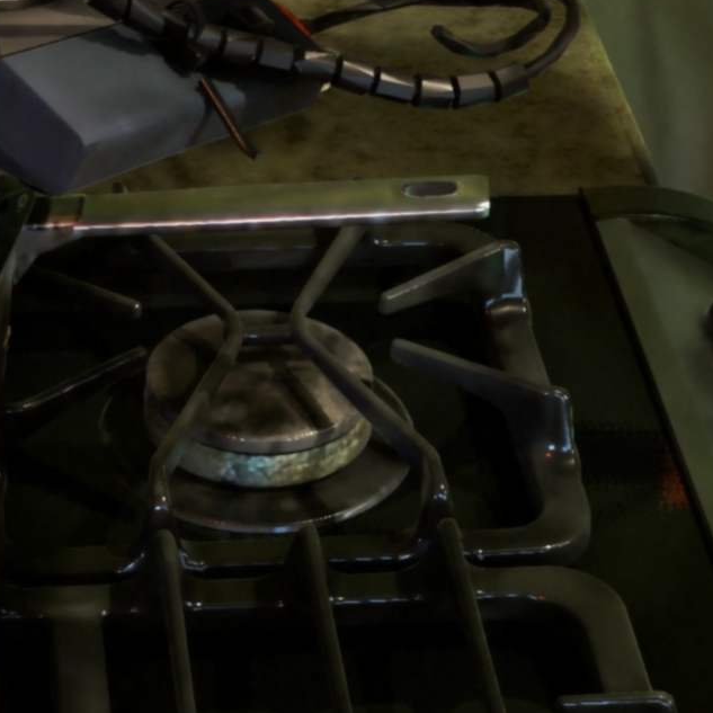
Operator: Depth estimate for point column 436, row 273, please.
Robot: 1183 millimeters
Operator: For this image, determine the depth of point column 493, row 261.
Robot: 1202 millimeters
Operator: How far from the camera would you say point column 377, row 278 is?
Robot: 1276 millimeters
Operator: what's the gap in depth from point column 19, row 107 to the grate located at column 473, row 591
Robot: 272 millimeters
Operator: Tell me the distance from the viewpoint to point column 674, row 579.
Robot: 1118 millimeters
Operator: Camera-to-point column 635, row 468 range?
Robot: 1174 millimeters
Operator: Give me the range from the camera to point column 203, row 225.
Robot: 1048 millimeters
